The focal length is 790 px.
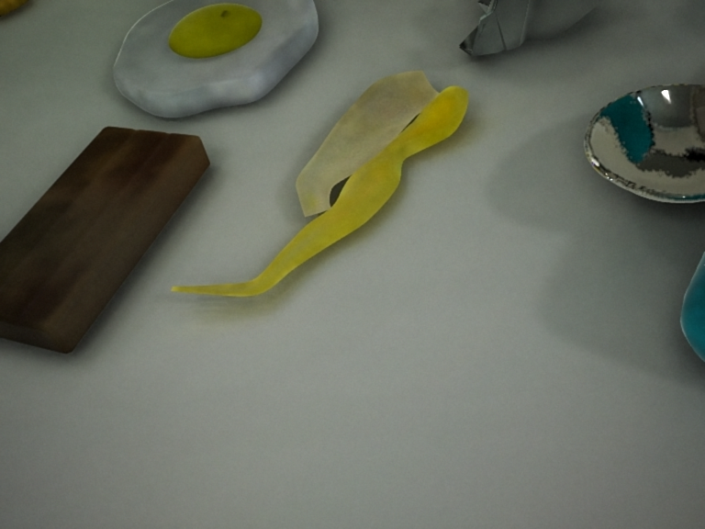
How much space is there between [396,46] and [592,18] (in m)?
0.058

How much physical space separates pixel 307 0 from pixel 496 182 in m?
0.103

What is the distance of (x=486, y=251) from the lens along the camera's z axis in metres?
0.176

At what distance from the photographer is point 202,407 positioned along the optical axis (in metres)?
0.160

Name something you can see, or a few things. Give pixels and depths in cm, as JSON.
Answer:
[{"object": "toy fried egg", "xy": [185, 75], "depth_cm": 23.6}, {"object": "toy chocolate bar", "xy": [98, 237], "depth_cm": 18.7}]

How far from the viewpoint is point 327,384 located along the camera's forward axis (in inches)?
6.25

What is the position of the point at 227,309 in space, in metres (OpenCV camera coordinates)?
(-0.028, 0.010, 0.178)

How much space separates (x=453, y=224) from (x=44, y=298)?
0.094 m

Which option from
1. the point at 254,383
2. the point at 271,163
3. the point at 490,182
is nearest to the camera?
the point at 254,383

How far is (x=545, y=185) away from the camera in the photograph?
0.187m

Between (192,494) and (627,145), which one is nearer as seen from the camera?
(192,494)

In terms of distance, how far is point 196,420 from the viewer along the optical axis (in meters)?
0.158

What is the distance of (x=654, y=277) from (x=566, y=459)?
4.6cm

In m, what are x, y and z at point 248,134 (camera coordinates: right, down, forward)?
(-0.029, -0.037, 0.223)

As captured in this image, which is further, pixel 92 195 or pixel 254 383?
pixel 92 195

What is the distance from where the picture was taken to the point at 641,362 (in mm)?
149

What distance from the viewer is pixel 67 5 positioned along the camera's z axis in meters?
0.304

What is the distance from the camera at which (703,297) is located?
13.1 cm
